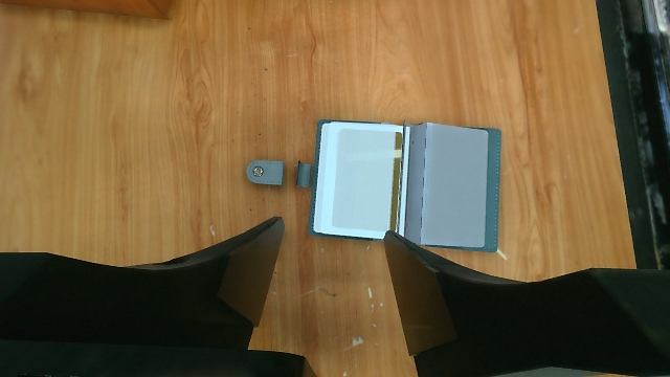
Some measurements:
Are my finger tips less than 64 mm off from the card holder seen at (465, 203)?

No

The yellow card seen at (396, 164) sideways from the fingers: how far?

Right 52 mm

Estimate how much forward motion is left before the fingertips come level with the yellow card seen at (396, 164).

About 59 mm

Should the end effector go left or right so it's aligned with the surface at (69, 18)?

Left

